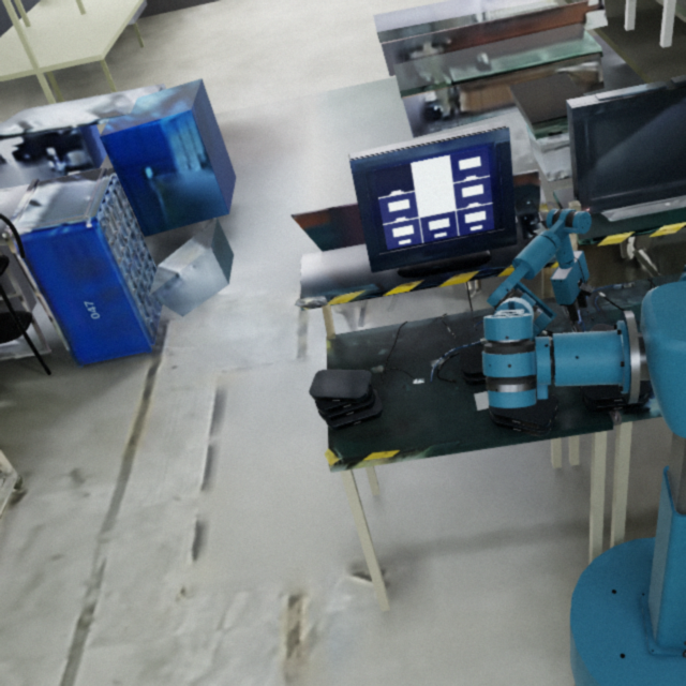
Next: depth of the spot at pixel (288, 486) minus depth of the lit screen near (422, 222).
0.73 meters
how far away is the lit screen near (422, 222) from the spot at pixel (288, 486)
1.27 meters
So how far is the spot at pixel (219, 404) from the spot at pixel (415, 227)?
1.56 meters
which is deeper the spot at pixel (219, 404) or the spot at pixel (652, 394)
The spot at pixel (219, 404)
